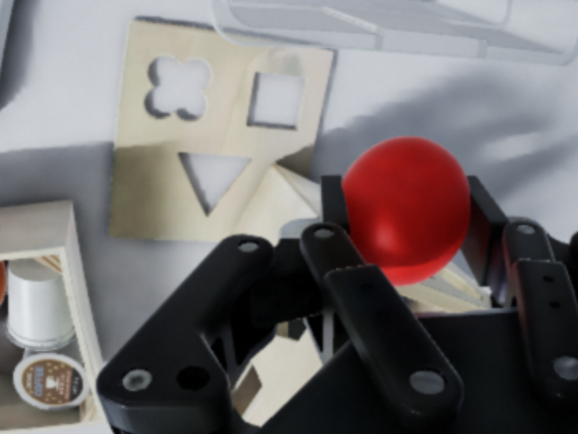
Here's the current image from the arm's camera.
The surface at (539, 72) is farther from the camera than the surface at (231, 274) by 10.3 inches.
Of the two, the surface at (90, 234) and the surface at (429, 315), the farther is the surface at (90, 234).
The camera is separated from the surface at (116, 277) by 12.8 inches.
Of the surface at (320, 257) and the surface at (125, 418), the one nearer the lens is the surface at (125, 418).
